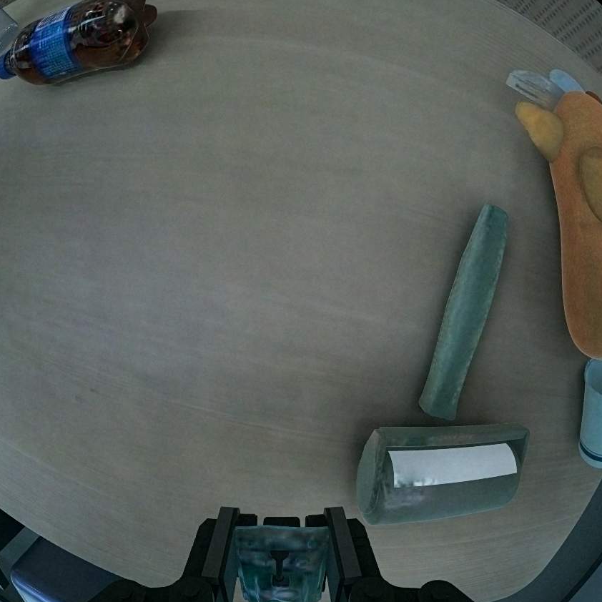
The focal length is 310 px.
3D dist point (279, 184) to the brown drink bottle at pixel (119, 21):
16.8 cm.
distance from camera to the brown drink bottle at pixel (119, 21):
11.9 cm.
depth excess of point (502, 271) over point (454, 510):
4.4 cm.
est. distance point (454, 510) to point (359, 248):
17.2 cm.
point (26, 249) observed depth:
17.1 cm.
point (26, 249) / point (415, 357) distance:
29.8 cm.
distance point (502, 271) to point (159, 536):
34.4 cm.
